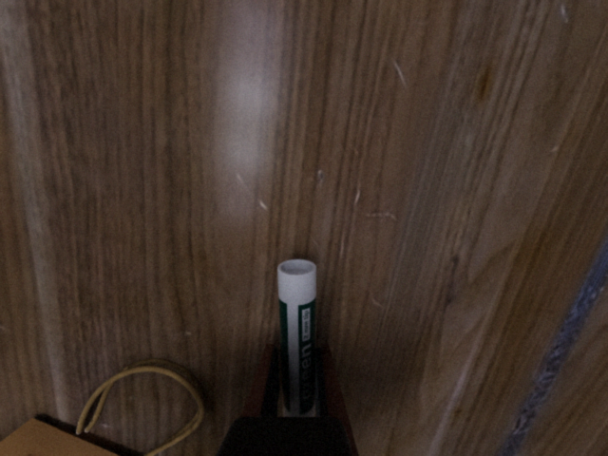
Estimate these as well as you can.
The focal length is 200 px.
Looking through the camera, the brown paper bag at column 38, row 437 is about 13 cm away.
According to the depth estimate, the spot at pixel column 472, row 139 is 11 cm from the camera.
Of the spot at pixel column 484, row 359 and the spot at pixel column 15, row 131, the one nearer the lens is the spot at pixel column 15, row 131.
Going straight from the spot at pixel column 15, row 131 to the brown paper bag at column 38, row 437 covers 19 cm.
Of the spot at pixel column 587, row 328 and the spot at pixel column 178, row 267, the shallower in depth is the spot at pixel column 178, row 267.
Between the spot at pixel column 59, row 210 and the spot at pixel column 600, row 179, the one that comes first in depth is the spot at pixel column 59, row 210.
